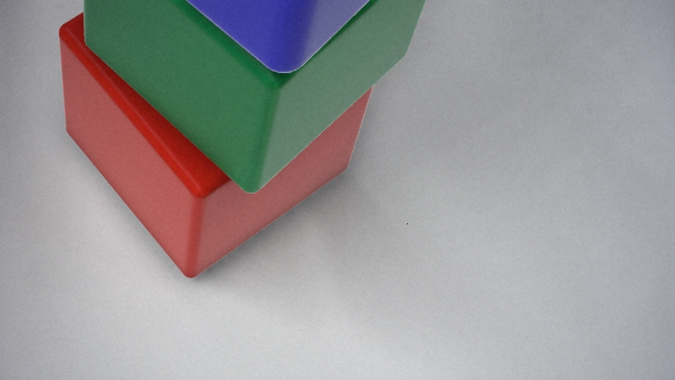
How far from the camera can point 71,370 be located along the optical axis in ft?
1.115

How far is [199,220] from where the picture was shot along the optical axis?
319 millimetres

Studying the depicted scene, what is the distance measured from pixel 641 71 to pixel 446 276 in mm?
80

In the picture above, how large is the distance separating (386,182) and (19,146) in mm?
89

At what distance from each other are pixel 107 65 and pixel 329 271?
7.7cm

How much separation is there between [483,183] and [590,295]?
0.038 m

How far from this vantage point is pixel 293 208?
1.191 feet

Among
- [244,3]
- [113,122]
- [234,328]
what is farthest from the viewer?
[234,328]

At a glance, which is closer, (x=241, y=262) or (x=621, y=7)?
(x=241, y=262)

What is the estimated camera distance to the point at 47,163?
35.9 centimetres

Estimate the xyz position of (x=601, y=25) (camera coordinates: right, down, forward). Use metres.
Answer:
(0.069, -0.043, 0.396)

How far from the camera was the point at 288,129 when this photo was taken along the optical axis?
290 mm

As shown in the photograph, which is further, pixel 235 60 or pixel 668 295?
pixel 668 295

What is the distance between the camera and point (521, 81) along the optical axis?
1.266 feet

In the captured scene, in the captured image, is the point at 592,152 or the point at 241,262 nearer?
the point at 241,262

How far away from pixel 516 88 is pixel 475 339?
69 mm

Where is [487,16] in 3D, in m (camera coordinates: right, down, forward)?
(0.039, -0.045, 0.392)

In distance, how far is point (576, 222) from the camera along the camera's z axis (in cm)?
37.2

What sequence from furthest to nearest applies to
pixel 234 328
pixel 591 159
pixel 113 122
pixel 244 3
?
pixel 591 159 > pixel 234 328 > pixel 113 122 > pixel 244 3

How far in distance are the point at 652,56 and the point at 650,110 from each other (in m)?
0.016

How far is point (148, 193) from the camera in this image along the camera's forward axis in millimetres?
334

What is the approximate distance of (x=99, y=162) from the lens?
0.352 meters

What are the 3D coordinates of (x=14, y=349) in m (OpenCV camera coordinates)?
(-0.073, 0.036, 0.340)
